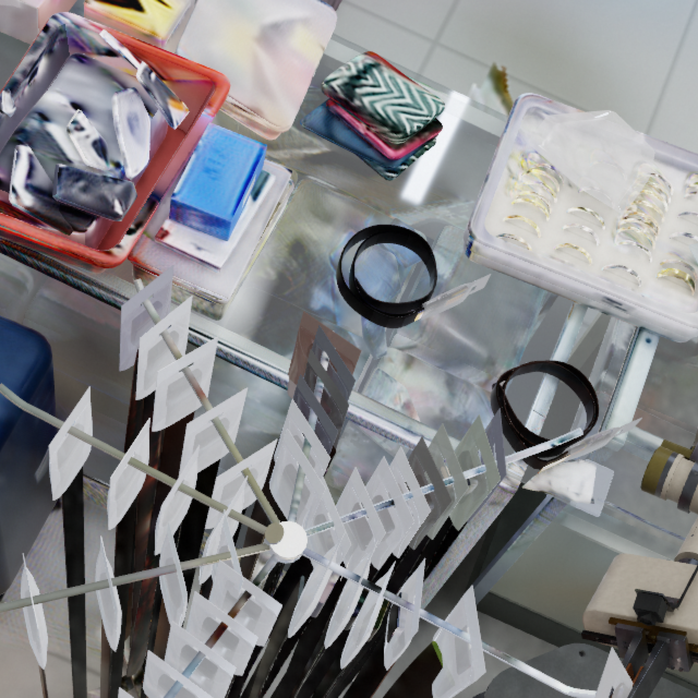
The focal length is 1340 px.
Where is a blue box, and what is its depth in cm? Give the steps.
Location: (225, 185)
Endpoints: (195, 229), (239, 134)
Size in the image = sqrt((239 - 195)**2 + (229 - 134)**2) = 105 px
Actual size ~ 15.3 cm
Distance = focal length * actual size / size in the image = 1340 * 15.3 / 105 = 195.3 cm
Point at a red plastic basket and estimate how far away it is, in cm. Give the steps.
Location: (77, 142)
Endpoints: (18, 244), (144, 42)
Size in the image = sqrt((144 - 18)**2 + (244 - 42)**2) = 238 px
Actual size ~ 35.9 cm
Distance = focal length * actual size / size in the image = 1340 * 35.9 / 238 = 202.1 cm
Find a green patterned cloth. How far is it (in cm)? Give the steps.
Location: (410, 108)
Endpoints: (339, 66), (424, 126)
Size in the image = sqrt((424 - 339)**2 + (126 - 66)**2) = 104 px
Actual size ~ 16.6 cm
Distance = focal length * actual size / size in the image = 1340 * 16.6 / 104 = 213.9 cm
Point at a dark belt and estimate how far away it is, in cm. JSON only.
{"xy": [575, 449], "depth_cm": 193.6}
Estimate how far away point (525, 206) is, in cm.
210.8
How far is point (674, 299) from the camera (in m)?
2.088
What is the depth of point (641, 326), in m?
2.092
